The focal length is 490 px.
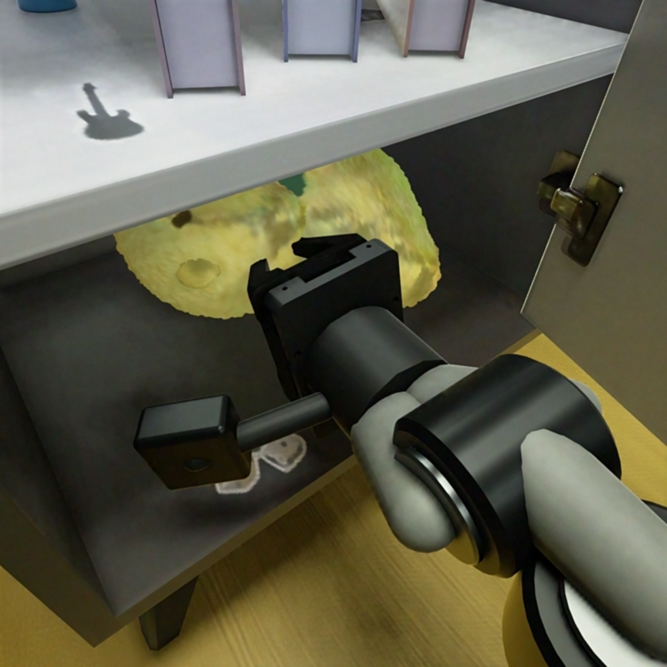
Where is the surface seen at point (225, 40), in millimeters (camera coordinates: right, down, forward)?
(-40, -109, 182)

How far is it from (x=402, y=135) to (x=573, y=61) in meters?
0.120

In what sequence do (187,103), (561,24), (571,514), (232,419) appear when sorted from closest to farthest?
(571,514) < (187,103) < (232,419) < (561,24)

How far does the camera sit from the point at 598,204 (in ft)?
1.012

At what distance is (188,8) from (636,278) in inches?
11.12

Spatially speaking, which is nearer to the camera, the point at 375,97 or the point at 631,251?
the point at 375,97

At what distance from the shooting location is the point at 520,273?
0.418 meters

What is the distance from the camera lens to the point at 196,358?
1.187 feet

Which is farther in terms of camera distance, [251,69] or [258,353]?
[258,353]

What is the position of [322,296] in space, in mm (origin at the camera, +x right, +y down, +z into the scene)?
(-5, -16, 218)

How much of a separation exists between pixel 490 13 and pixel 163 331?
317mm

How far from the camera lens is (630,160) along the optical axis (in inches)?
11.20

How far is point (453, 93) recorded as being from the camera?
20.7 cm

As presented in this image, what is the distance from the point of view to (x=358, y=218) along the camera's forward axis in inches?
11.31

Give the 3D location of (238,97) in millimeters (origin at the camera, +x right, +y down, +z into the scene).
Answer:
(-37, -92, 192)

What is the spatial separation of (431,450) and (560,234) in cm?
26.2

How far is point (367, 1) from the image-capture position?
332mm

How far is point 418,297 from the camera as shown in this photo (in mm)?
314

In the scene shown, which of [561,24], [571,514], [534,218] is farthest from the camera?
[534,218]

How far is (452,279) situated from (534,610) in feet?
1.099

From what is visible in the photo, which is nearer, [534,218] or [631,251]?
[631,251]

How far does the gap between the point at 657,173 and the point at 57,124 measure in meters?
0.295

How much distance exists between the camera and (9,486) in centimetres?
16.3
